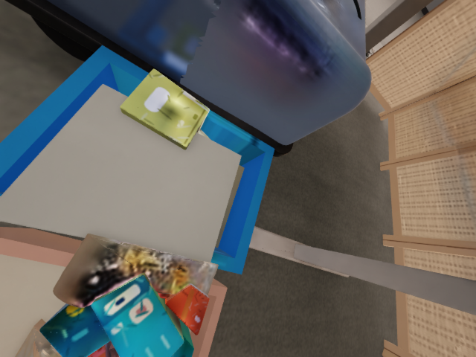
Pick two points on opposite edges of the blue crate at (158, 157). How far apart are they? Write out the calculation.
True size ≈ 29.1 cm
Edges: (116, 240), (154, 69)
Size in pixels = √((154 - 116)² + (240 - 69)²) = 175 px
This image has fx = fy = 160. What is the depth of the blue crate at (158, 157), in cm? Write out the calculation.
Depth = focal length × true size / size in pixels = 160 × 29.1 / 175 = 26.6 cm
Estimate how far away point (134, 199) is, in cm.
24.1
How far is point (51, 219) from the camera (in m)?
0.20
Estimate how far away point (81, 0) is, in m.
0.24
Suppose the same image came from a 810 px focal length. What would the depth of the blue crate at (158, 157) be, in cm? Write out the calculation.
Depth = focal length × true size / size in pixels = 810 × 29.1 / 175 = 134.7 cm
